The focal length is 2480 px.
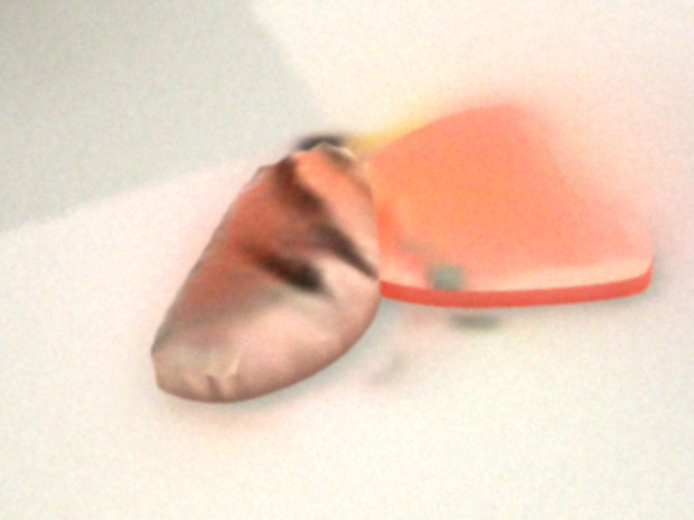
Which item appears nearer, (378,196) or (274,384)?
(274,384)

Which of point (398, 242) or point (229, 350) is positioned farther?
point (398, 242)

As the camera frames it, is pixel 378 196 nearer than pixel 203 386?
No

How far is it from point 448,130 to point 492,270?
2.48 inches

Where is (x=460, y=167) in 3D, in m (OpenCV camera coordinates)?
(0.030, -0.024, 0.654)

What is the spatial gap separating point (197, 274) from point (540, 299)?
85 mm

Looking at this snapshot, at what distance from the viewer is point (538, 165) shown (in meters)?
0.65

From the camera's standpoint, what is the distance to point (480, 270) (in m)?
0.62

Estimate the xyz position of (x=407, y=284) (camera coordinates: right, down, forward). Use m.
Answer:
(0.015, 0.006, 0.617)

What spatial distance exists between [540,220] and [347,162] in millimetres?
55

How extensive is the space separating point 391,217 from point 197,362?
7.5 centimetres

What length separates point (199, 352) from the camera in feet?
1.95

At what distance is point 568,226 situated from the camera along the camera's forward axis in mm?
630

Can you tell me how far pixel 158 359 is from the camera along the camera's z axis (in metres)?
0.59

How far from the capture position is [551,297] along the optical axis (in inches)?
24.11

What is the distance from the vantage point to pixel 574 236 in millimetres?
626

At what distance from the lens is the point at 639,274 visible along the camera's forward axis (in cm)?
61.2

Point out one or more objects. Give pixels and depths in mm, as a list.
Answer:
- flat coral-red slab [503,194]: 643 mm
